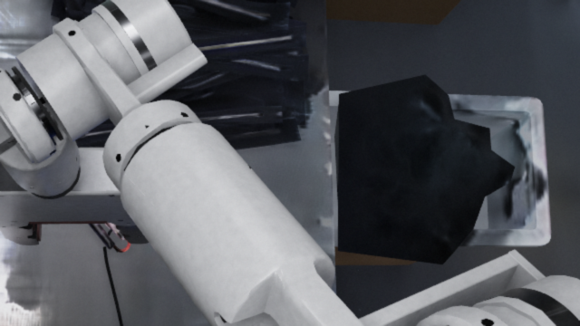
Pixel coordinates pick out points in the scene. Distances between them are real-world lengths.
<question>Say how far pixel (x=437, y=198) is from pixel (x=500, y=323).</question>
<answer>~103.4 cm</answer>
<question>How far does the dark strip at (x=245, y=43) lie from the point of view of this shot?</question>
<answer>~120.4 cm</answer>
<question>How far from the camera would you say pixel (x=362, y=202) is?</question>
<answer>~151.4 cm</answer>
